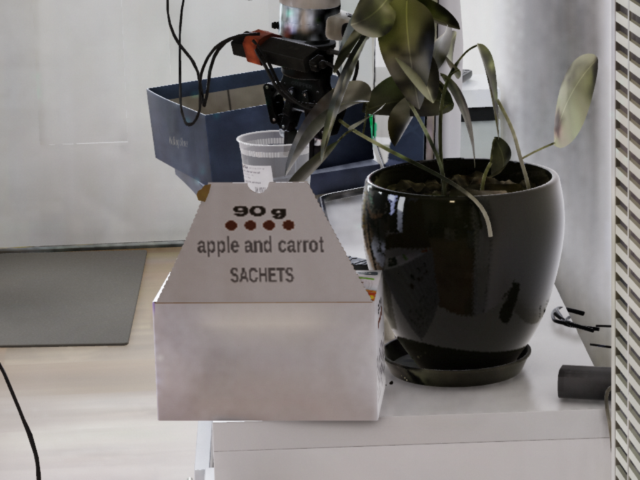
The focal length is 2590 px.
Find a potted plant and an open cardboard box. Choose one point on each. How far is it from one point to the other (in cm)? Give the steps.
Potted plant: at (462, 214), depth ≈ 291.7 cm
Open cardboard box: at (244, 355), depth ≈ 287.0 cm
Gap across the image ≈ 29.0 cm
Depth gap = 291.7 − 287.0 = 4.7 cm
Straight-line distance = √(gap across the image² + depth gap²) = √(29.0² + 4.7²) = 29.4 cm
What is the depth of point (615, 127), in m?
2.394
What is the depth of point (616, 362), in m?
2.441
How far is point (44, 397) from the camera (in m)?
5.059
